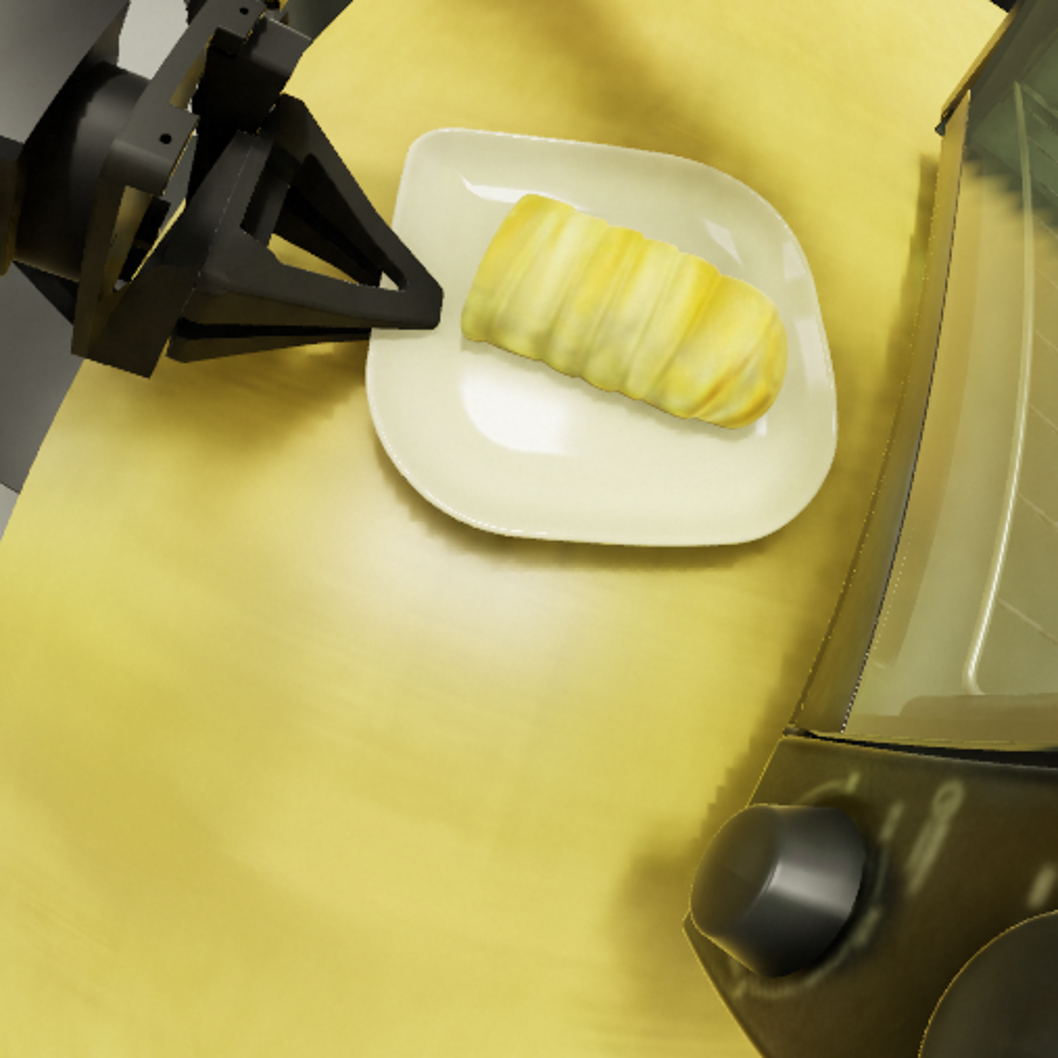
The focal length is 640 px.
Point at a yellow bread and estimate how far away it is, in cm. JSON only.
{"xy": [731, 339], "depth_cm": 17.0}
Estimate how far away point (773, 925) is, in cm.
8.2
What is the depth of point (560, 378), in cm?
19.2
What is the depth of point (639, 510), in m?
0.18
